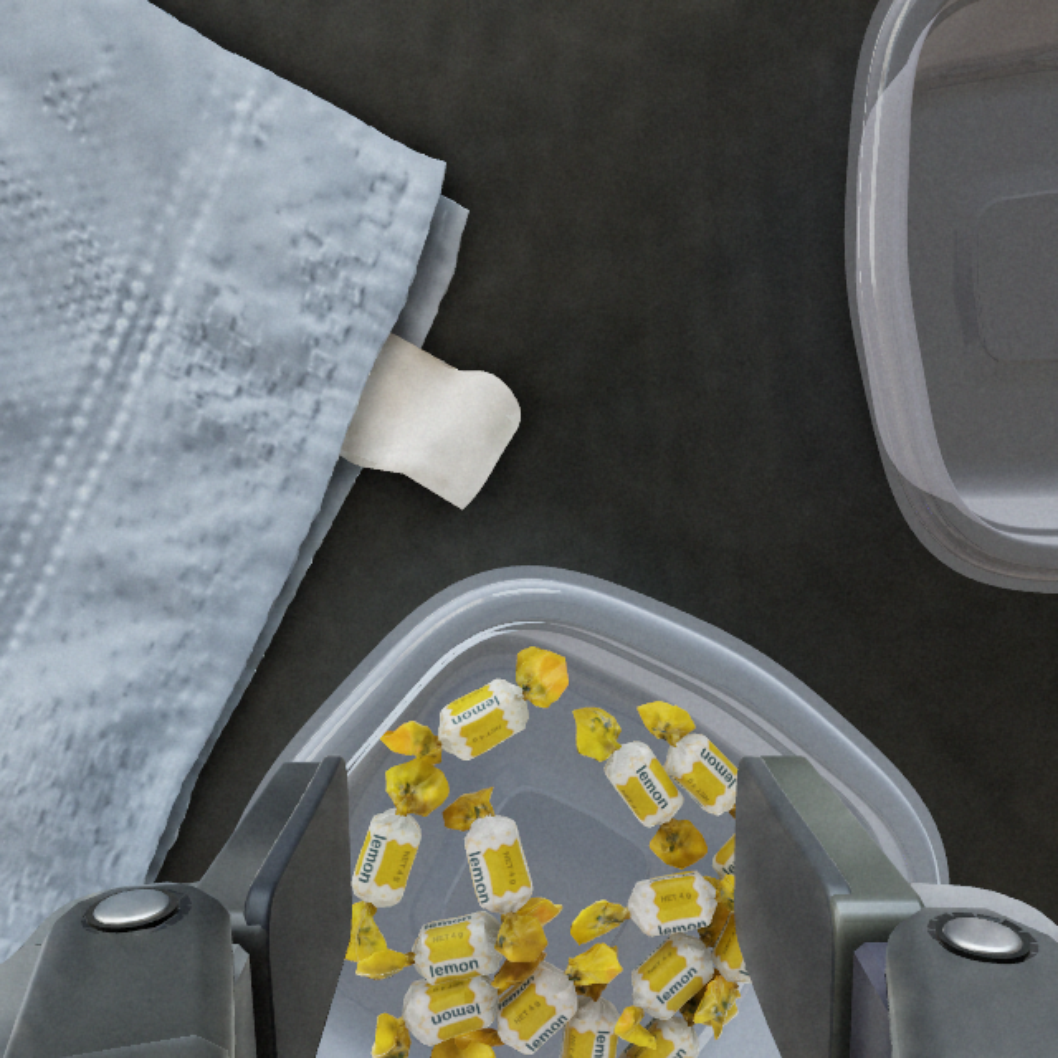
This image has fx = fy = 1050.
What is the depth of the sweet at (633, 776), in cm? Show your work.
Actual size: about 5.8 cm
Endpoints: (582, 707), (697, 861)
Size in the image = sqrt((697 - 582)^2 + (861 - 707)^2) = 192 px
Depth = focal length * actual size / size in the image = 1050 * 5.8 / 192 = 31.7 cm
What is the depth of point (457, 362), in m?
0.301
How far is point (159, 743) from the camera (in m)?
0.282
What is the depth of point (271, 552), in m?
0.286
